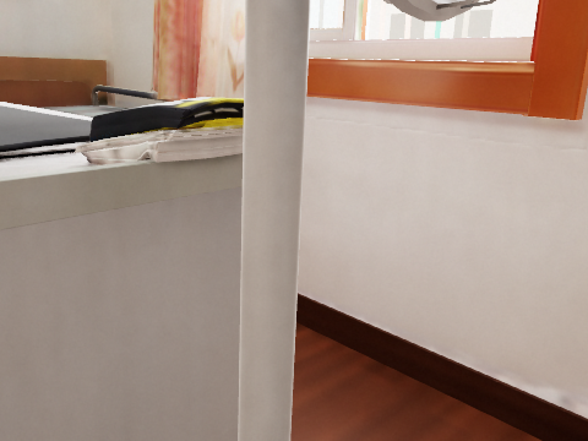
Could you tell me how far apart the standing fan at pixel <282, 163> and the window at pixel <471, 69> really are? [millimeters]
Answer:
about 1123 millimetres
Could you tell me how far apart the spot at pixel <255, 59> and the spot at pixel <218, 418> really are? [millimeters]
Answer:
about 456 millimetres
Could you tell me how far apart the spot at pixel <233, 401> and the spot at pixel <270, 30> really are? [millimeters]
Answer:
about 467 millimetres
Could you tell me how far apart the spot at pixel <508, 439> and the spot at pixel <393, 406> really are? [millimeters]
Answer:
about 269 millimetres
From this vantage point, how far off is the window at pixel <471, 69>? [millimeters]
Answer:
about 1285 millimetres
So how far away from us is the standing fan at pixel <282, 163> in this picture? [millimeters]
Answer:
about 282 millimetres
depth of the spot at pixel <61, 361>
[millimeters]
Answer:
about 452 millimetres
How much distance separates the camera from the spot at pixel <218, 418>? [millimeters]
Answer:
about 613 millimetres
